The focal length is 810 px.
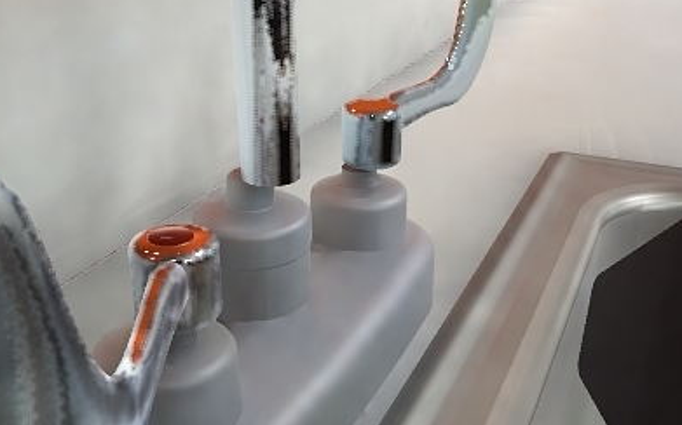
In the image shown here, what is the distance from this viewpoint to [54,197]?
0.267 m

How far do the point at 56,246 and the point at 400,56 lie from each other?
0.356 m

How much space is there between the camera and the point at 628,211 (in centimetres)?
36.8

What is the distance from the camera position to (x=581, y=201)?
35.7cm

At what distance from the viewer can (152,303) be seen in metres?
0.135

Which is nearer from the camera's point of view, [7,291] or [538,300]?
[7,291]

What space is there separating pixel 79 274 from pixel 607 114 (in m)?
0.332

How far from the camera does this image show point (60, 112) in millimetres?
263

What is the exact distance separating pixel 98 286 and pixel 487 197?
6.89 inches

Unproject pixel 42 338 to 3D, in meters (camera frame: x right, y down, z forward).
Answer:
(-0.027, 0.012, 0.072)

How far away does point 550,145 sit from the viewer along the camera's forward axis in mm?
434

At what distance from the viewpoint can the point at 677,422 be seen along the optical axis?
0.066 metres

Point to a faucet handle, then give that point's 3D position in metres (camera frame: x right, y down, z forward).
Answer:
(367, 150), at (0.007, -0.018, 0.240)

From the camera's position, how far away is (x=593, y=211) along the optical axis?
0.348m

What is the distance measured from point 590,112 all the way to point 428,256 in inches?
10.99

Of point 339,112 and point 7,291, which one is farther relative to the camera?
point 339,112

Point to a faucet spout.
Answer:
(262, 72)

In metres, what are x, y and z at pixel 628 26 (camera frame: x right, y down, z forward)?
(0.254, -0.164, 0.750)
